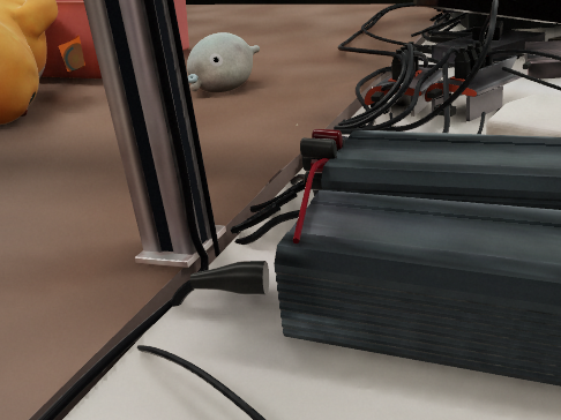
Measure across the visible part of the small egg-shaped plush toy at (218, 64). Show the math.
Real size ~ 7.7 cm
Edge pixels: (189, 53), (249, 76)
Apparent size = sqrt((249 - 189)**2 + (76 - 53)**2) = 64 px
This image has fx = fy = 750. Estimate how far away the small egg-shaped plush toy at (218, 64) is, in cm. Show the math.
Depth = focal length * real size / apparent size = 750 * 7.7 / 64 = 90.2 cm
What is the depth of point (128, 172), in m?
0.514
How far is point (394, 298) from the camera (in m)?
0.415
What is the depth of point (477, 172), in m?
0.528
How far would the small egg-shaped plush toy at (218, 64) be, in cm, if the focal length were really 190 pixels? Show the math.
Depth = focal length * real size / apparent size = 190 * 7.7 / 64 = 22.9 cm
